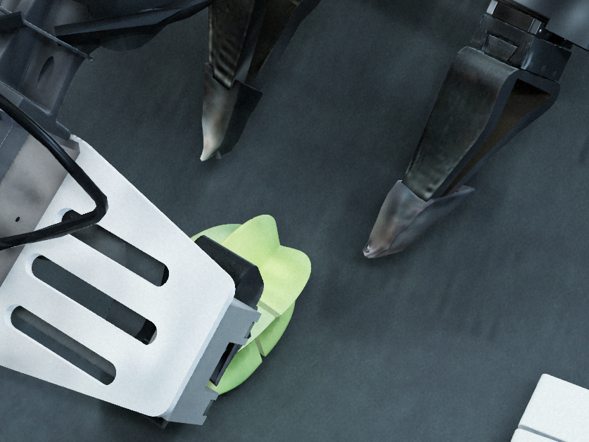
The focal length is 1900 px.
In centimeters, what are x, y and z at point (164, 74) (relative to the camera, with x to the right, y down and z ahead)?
(-5.1, -5.7, 74.4)

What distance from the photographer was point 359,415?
25.37 inches

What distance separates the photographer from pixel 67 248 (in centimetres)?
50.9

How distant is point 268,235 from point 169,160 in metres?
0.081

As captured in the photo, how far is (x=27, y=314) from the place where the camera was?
20.76 inches

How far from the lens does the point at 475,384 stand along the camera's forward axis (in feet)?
2.142

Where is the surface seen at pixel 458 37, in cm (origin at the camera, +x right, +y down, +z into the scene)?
(6.6, -7.3, 75.9)

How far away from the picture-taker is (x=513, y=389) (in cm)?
65.2

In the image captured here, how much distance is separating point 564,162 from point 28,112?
0.947 ft

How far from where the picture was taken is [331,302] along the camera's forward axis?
674 mm

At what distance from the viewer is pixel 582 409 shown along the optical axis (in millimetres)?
601

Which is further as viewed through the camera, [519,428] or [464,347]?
[464,347]

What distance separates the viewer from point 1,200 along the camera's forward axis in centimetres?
49.1

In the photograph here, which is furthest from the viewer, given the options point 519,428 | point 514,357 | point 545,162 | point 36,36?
point 545,162

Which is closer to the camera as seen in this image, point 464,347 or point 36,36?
point 36,36

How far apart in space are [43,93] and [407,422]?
0.683ft

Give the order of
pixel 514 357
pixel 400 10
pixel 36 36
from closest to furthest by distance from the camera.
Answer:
pixel 36 36, pixel 514 357, pixel 400 10

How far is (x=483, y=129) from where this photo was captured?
0.610 meters

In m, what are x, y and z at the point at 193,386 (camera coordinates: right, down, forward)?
(-0.026, 0.044, 0.498)

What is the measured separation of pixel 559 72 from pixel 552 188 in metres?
0.081

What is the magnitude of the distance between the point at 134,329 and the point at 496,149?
0.614 ft

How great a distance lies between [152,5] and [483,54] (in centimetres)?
15.6

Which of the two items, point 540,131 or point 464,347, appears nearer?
point 464,347
